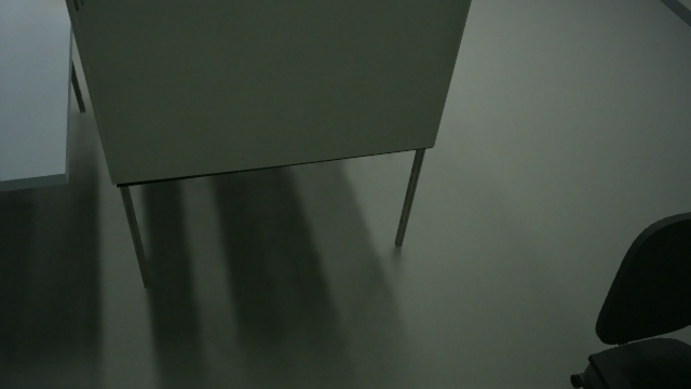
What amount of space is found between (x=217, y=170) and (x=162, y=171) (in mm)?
201

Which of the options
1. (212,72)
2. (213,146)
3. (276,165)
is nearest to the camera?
(212,72)

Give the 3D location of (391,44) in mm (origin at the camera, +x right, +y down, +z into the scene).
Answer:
(159, -519, 2166)

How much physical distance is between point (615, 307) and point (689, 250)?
282mm

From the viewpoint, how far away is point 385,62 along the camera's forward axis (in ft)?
7.265

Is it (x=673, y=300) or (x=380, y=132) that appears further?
(x=380, y=132)

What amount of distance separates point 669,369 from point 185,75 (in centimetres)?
195.7

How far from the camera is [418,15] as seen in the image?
2.108 metres

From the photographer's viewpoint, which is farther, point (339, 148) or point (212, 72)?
point (339, 148)

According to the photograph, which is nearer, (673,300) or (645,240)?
(645,240)

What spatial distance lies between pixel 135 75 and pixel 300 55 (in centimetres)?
53.9

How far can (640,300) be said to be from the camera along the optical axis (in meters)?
2.020

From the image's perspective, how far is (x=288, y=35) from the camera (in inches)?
80.07

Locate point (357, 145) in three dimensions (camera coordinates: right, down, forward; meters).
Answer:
(0.049, -0.195, 2.474)

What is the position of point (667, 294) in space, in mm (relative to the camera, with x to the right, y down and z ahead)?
(1056, 327, 2043)

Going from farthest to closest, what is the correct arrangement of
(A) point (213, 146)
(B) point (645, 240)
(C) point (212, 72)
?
1. (A) point (213, 146)
2. (C) point (212, 72)
3. (B) point (645, 240)

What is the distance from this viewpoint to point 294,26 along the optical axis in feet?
6.614

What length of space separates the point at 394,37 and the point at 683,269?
120.6cm

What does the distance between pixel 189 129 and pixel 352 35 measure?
2.162ft

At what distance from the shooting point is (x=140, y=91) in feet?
6.702

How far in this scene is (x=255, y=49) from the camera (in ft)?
6.691

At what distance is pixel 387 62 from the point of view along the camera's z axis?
221.6 cm

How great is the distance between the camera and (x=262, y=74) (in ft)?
6.943
